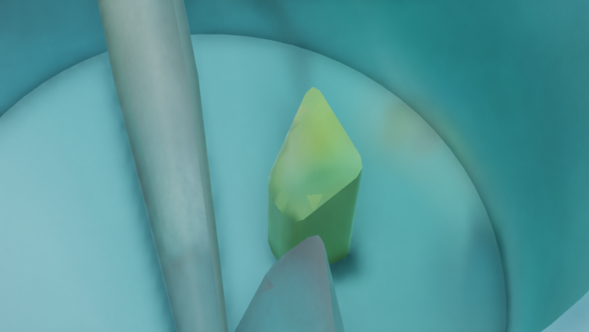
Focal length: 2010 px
please estimate depth for the spot at x=498, y=171
[centimetres] Return JSON. Answer: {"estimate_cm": 54.5}
Guess how far the spot at x=485, y=2 is from the lens. [centimetres] Return JSON. Answer: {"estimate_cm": 51.8}
Tell me the distance between the camera and the spot at x=272, y=297. [centimetres] Return JSON. Answer: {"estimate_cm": 49.2}
24 cm — is the spot at x=482, y=52 closer than that to the camera? Return JSON. Answer: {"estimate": false}
What's the camera's distance to the spot at x=439, y=18? [centimetres] Return JSON. Answer: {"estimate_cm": 53.7}
